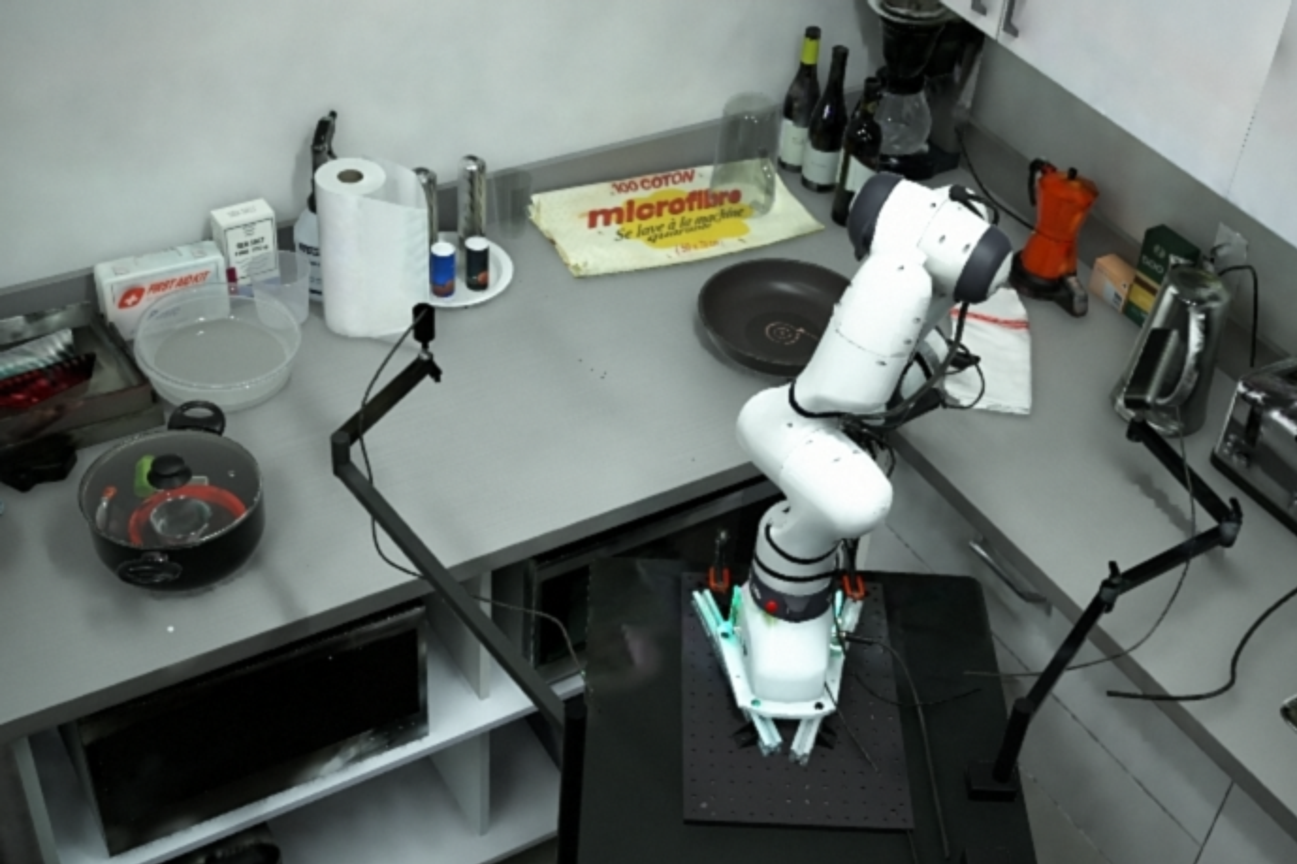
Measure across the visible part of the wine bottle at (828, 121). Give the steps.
Actual span ≈ 29.9 cm
Opposite edges: (814, 191), (844, 47)
Apparent span = sqrt((844 - 814)^2 + (191 - 47)^2) = 147 px
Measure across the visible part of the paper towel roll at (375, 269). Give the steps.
Actual span ≈ 30.5 cm
Opposite edges: (367, 156), (380, 338)
Apparent span = sqrt((380 - 367)^2 + (338 - 156)^2) = 182 px
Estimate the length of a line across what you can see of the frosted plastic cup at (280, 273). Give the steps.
Actual span ≈ 11.0 cm
Opposite edges: (258, 256), (308, 294)
Apparent span = sqrt((308 - 258)^2 + (294 - 256)^2) = 63 px
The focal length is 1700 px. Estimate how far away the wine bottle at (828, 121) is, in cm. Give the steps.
Distance = focal length * actual span / apparent span = 1700 * 29.9 / 147 = 345.8 cm
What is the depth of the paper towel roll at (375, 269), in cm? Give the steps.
Distance = focal length * actual span / apparent span = 1700 * 30.5 / 182 = 284.9 cm
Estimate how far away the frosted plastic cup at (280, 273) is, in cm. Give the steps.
Distance = focal length * actual span / apparent span = 1700 * 11.0 / 63 = 296.8 cm
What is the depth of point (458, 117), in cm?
301.1
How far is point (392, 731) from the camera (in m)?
2.704
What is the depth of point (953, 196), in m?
2.143
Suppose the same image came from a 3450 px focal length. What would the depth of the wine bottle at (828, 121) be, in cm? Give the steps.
Distance = focal length * actual span / apparent span = 3450 * 29.9 / 147 = 701.7 cm
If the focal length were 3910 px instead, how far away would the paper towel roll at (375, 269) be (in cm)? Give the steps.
Distance = focal length * actual span / apparent span = 3910 * 30.5 / 182 = 655.2 cm
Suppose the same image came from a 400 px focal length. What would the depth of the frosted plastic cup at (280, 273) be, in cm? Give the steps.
Distance = focal length * actual span / apparent span = 400 * 11.0 / 63 = 69.8 cm
